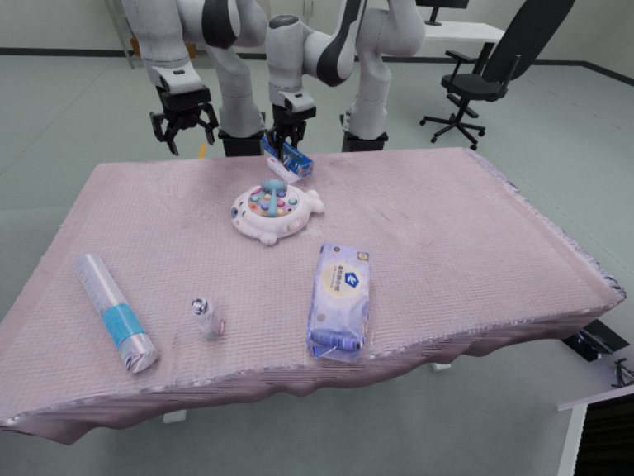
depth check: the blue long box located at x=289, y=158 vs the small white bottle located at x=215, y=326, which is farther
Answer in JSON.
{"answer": "blue long box"}
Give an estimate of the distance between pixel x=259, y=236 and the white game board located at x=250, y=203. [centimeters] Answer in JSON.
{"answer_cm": 9.8}
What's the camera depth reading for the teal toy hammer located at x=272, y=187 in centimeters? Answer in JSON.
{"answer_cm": 71.6}
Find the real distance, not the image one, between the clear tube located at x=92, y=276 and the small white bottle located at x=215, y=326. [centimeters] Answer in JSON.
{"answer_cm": 28.3}
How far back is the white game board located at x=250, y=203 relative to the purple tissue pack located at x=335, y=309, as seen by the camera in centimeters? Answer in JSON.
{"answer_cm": 23.6}
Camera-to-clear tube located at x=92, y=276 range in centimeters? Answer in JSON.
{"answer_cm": 53.6}
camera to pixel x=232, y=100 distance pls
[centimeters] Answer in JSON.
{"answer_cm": 92.5}
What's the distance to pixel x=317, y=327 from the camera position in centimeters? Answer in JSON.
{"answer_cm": 45.1}
